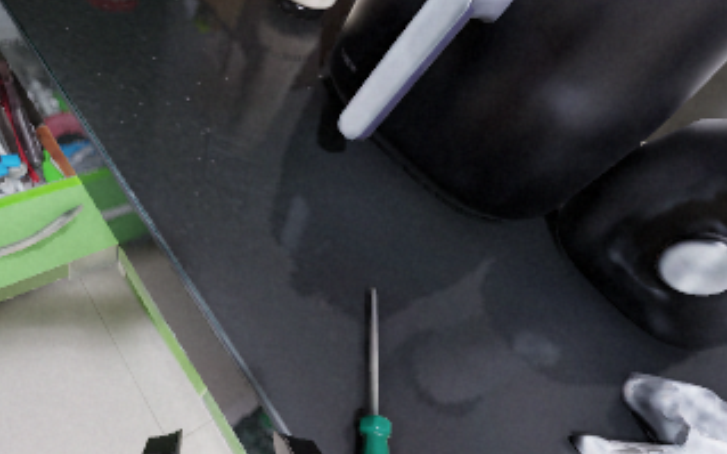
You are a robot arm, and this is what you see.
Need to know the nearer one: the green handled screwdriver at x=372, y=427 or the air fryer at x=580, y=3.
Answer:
The nearer one is the green handled screwdriver.
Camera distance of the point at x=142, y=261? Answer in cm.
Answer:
33 cm, roughly.
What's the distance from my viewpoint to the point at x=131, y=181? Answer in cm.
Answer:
Looks like 31 cm.
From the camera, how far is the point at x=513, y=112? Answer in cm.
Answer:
Close to 40 cm.
